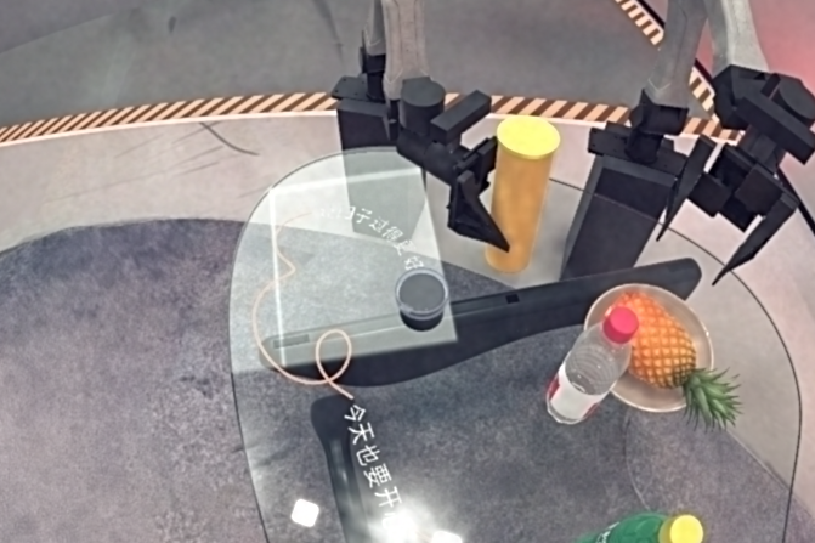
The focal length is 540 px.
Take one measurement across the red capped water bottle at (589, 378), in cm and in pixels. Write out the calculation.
Actual size ≈ 5.9 cm
Edge pixels: (564, 360), (608, 391)
Size in the image = sqrt((608 - 564)^2 + (391 - 360)^2) = 54 px
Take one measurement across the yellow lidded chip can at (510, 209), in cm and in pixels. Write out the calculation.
Actual size ≈ 6.3 cm
Edge pixels: (490, 205), (540, 215)
Size in the image = sqrt((540 - 490)^2 + (215 - 205)^2) = 51 px
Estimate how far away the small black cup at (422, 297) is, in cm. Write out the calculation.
Actual size ≈ 8.5 cm
Edge pixels: (422, 267), (422, 331)
Size in the image = 331 - 267 = 64 px
Depth = focal length * actual size / size in the image = 540 * 8.5 / 64 = 71.7 cm
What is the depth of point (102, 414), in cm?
105.4
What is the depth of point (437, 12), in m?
1.833
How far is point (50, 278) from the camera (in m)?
1.237
